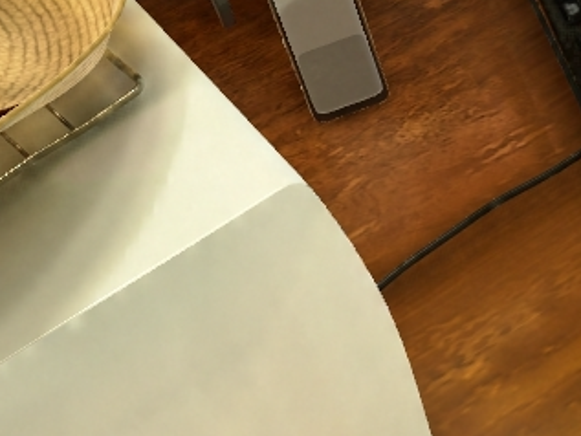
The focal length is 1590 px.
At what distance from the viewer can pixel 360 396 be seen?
59.5cm

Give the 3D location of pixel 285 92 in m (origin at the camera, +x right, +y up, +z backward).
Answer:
(-0.003, 0.069, -0.876)

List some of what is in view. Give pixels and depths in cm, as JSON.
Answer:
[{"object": "glass jar", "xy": [349, 54], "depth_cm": 81.7}]

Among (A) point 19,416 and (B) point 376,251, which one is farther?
(B) point 376,251

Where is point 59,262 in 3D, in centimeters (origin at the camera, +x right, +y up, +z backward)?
(-7.6, -1.5, -52.7)

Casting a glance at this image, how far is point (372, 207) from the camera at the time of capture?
79.4 cm

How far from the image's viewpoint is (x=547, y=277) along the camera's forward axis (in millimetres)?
729

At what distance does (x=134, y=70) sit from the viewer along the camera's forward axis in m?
0.588

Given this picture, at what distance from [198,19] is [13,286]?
445 millimetres

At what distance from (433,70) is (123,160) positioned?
0.332m

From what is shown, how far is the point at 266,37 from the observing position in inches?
36.01

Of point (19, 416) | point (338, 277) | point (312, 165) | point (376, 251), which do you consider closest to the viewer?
point (19, 416)

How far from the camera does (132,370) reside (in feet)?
1.745

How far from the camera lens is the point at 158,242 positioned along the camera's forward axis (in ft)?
1.706

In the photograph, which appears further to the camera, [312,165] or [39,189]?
[312,165]

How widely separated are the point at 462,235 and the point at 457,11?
17.0 centimetres

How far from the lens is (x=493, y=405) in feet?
2.258

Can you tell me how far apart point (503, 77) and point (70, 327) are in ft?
1.266
